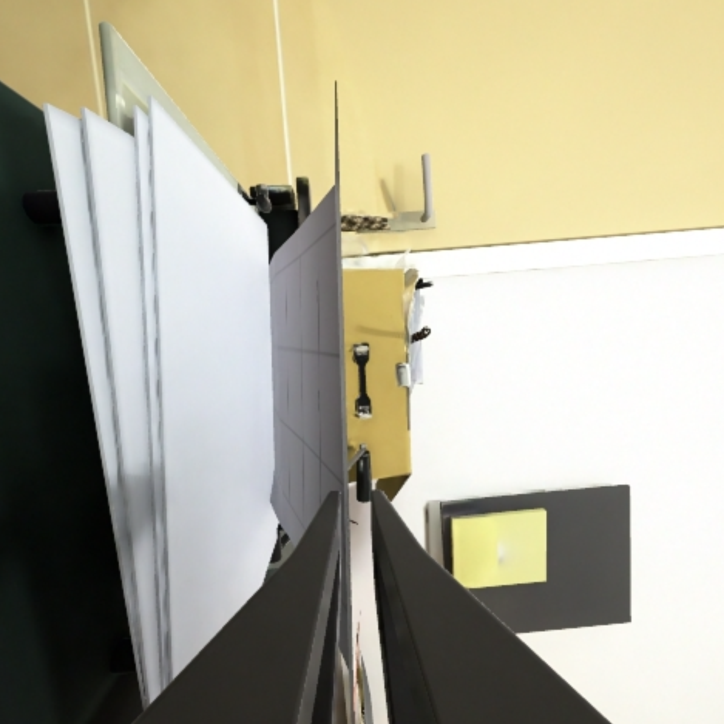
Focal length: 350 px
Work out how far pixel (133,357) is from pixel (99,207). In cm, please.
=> 5.3
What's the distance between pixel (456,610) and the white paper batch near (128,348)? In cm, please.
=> 13.4
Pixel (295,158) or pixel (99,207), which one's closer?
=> pixel (99,207)
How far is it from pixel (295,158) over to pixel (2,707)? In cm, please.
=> 89.4
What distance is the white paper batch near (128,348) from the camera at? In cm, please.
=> 13.0
